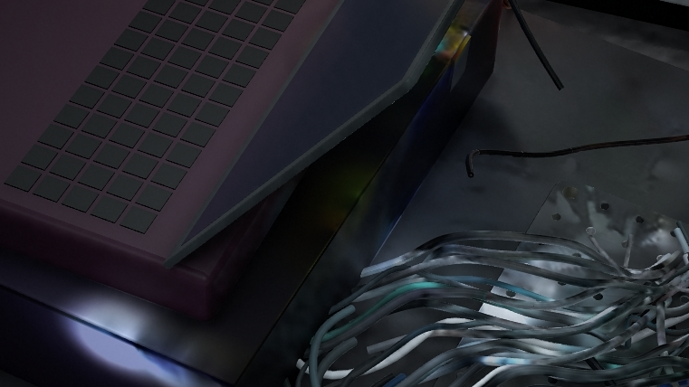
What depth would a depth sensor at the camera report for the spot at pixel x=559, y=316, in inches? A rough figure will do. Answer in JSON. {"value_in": 42}
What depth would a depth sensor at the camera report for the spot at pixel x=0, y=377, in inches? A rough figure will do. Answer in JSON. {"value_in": 42}
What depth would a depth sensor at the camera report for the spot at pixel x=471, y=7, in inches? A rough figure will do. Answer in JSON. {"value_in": 46}
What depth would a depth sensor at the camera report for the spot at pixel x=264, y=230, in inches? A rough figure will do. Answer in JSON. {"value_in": 40}
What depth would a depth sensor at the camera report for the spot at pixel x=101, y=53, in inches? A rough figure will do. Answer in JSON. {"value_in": 42}
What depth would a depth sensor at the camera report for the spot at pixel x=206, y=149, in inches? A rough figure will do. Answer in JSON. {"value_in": 40}
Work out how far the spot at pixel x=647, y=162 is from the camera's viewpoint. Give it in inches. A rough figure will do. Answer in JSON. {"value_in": 47}
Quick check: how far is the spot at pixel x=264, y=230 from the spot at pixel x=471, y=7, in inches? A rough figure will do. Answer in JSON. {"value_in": 10}
